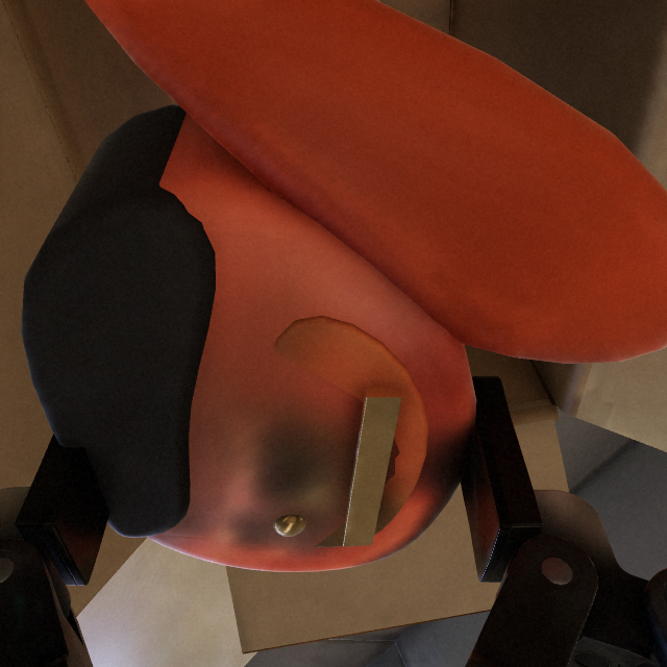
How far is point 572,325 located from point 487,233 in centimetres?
2.5

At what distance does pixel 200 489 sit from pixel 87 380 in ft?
0.113

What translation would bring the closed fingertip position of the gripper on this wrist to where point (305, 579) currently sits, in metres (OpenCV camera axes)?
(-0.007, 0.131, 0.217)

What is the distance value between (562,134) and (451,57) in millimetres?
19

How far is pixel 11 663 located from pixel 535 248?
0.310 ft

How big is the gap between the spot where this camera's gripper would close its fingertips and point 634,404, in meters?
0.246

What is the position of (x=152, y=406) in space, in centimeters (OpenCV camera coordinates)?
(-3.1, 1.3, 10.9)

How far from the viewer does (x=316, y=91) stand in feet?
0.256

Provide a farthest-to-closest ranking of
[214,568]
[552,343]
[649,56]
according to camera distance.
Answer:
1. [214,568]
2. [649,56]
3. [552,343]

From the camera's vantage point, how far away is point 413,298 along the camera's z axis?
101mm

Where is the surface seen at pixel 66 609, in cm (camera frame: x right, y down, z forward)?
(-4.6, 4.7, 11.0)

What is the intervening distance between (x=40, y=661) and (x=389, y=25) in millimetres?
97

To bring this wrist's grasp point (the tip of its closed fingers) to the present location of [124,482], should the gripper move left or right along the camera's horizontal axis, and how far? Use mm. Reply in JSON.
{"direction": "left", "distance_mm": 31}

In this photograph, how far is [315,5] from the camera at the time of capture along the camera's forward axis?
0.076 meters

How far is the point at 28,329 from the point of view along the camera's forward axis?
3.86 inches

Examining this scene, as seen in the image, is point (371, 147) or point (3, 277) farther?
point (3, 277)

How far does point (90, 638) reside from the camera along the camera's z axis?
108.6cm

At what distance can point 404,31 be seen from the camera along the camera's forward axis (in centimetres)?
7.9

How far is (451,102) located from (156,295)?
0.049m

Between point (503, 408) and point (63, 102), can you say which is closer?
point (503, 408)

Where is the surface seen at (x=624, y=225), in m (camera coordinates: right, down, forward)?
(0.042, -0.016, 0.093)

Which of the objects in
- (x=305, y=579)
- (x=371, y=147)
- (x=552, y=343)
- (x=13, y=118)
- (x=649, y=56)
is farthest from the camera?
(x=305, y=579)

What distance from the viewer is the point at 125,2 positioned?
0.073m

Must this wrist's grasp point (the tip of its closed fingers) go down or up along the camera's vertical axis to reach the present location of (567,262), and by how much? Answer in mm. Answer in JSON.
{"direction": "up", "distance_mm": 19}

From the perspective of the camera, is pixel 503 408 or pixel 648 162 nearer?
pixel 503 408

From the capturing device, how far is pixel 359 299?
0.324 ft

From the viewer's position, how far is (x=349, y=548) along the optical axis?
0.151 m
